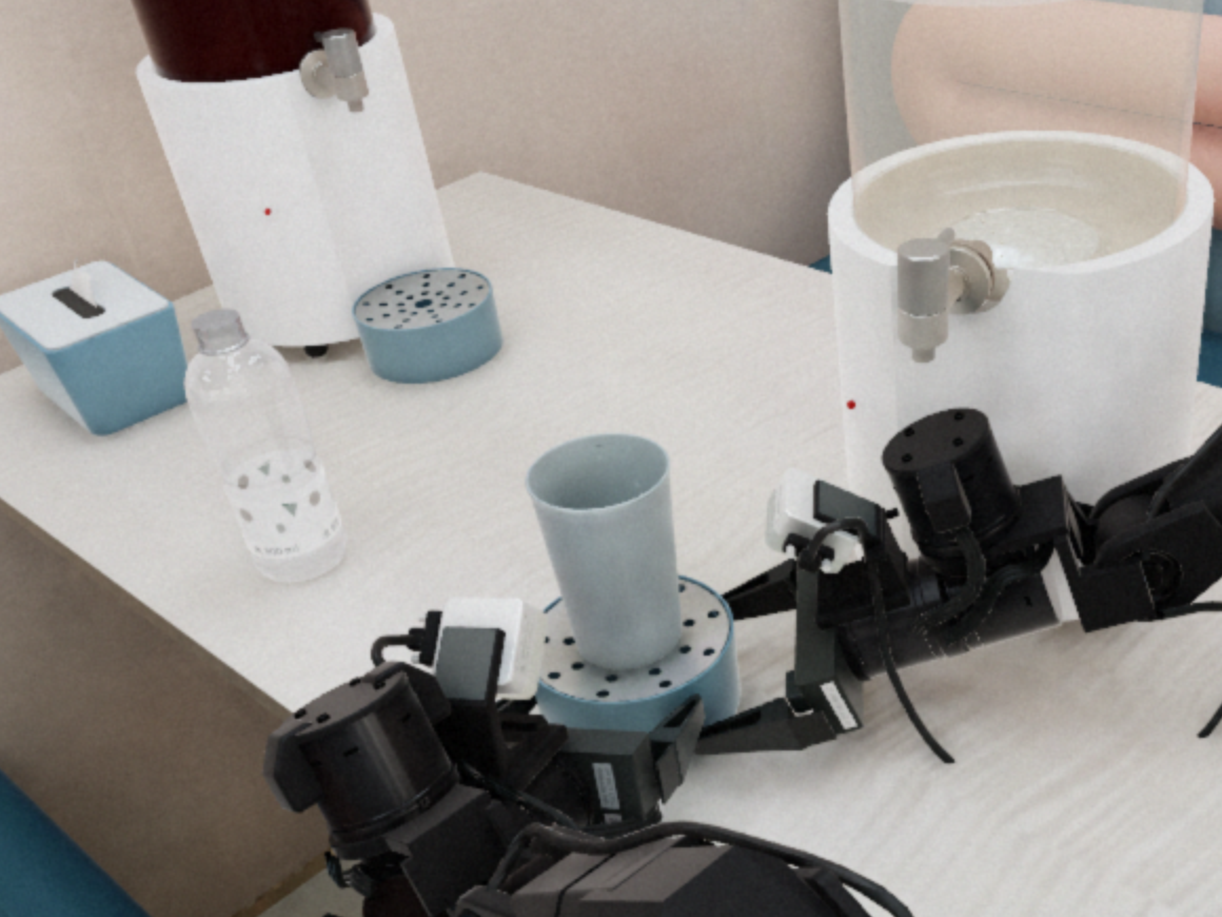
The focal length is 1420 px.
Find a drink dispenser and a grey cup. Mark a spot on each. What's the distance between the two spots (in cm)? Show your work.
Drink dispenser: pixel (310, 165), depth ≈ 113.0 cm
Grey cup: pixel (609, 532), depth ≈ 70.8 cm
Offset across the image ≈ 43.5 cm
Depth offset = 113.0 - 70.8 = 42.2 cm
Total distance = √(offset across the image² + depth offset²) = √(43.5² + 42.2²) = 60.6 cm
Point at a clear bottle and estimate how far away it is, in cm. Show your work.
Location: (287, 471)
Opposite edges: (227, 354), (311, 579)
Size in pixels = √((311 - 227)² + (579 - 354)²) = 240 px
True size ≈ 16.1 cm
Distance from the camera = focal length · true size / size in pixels = 1420 · 16.1 / 240 = 95.3 cm
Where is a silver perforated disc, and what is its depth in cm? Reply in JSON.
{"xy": [582, 686], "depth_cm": 76.3}
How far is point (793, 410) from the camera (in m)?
1.09
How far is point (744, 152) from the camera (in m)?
1.87
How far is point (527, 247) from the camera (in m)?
1.39
